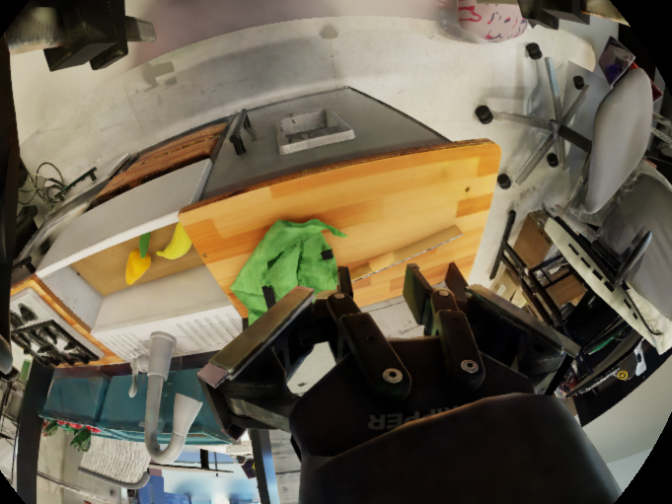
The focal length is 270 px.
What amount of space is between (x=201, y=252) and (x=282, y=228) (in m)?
0.103

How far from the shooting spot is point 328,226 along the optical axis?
29.2 centimetres

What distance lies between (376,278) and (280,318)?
30.3cm

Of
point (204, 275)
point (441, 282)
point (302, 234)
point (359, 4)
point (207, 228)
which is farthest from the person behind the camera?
point (359, 4)

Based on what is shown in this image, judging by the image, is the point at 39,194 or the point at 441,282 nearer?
the point at 441,282

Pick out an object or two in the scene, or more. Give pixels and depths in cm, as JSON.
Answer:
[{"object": "white sink", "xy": [160, 322], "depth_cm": 34.8}, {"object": "grey tap", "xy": [171, 453], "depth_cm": 21.3}, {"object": "stove", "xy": [75, 356], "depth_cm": 31.8}]

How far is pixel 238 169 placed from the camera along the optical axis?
1.094ft

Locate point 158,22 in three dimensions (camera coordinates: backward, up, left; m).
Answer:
(-0.404, 0.627, 0.463)

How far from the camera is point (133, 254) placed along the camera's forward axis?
33.2 centimetres

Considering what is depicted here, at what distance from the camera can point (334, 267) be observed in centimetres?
34.7

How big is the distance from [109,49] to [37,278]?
438 millimetres

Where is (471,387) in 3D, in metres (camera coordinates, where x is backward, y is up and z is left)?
(-0.065, -0.040, -0.041)

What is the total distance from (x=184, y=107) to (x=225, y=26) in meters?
0.264

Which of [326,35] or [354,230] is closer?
[354,230]

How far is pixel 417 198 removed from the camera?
0.305 m

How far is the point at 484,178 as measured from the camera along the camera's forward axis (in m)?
0.306

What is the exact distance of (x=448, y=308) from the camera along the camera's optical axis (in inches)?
4.36

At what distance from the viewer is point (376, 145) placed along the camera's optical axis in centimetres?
32.2
